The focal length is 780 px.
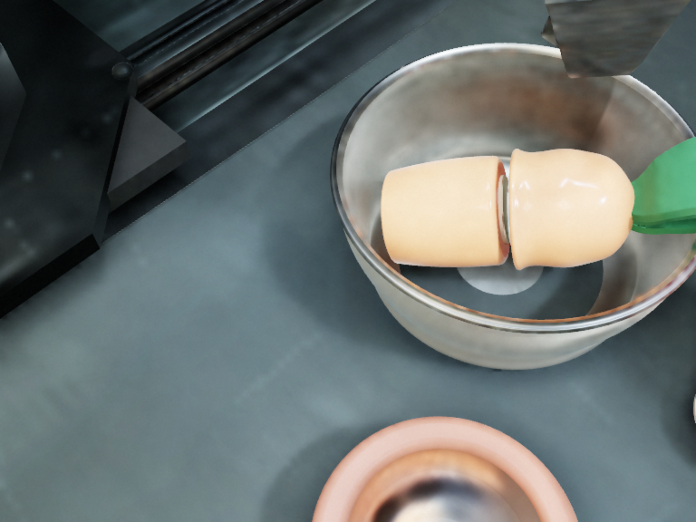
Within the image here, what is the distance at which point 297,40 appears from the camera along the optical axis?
358mm

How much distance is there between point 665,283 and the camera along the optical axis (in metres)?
0.217

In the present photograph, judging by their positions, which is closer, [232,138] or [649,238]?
[649,238]

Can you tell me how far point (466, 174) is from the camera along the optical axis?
0.249 m

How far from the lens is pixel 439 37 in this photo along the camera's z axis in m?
0.353

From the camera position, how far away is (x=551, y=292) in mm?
274

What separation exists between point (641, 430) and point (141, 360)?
6.41 inches

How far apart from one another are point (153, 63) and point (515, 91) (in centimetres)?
14.6

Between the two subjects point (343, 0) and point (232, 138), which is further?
point (343, 0)

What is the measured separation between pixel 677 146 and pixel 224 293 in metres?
0.156

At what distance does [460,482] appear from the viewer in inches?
8.58

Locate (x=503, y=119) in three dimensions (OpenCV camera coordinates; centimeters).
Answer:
(5.9, -5.4, 29.7)

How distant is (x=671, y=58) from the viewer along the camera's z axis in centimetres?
34.2

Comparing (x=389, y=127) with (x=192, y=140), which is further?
(x=192, y=140)

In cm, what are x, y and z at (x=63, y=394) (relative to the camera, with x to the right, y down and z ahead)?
(-9.3, 4.4, 25.7)

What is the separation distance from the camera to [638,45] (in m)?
0.155

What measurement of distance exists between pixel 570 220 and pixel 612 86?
66 millimetres
